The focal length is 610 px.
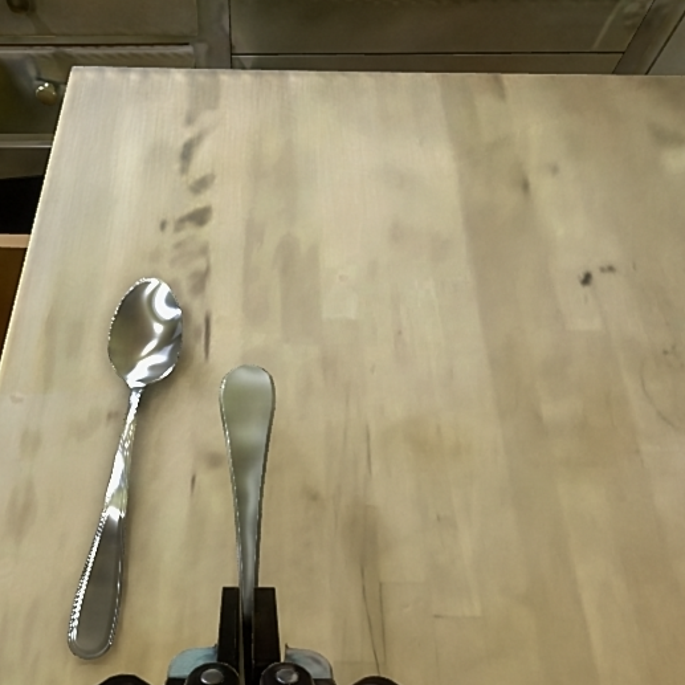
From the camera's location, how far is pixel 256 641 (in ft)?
0.480

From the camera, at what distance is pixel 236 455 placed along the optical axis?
20.3 centimetres

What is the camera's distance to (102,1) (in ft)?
2.544

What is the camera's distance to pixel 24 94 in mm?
874

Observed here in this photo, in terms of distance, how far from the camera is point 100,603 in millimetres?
262

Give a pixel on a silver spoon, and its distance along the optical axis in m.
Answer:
(157, 350), 0.335 m
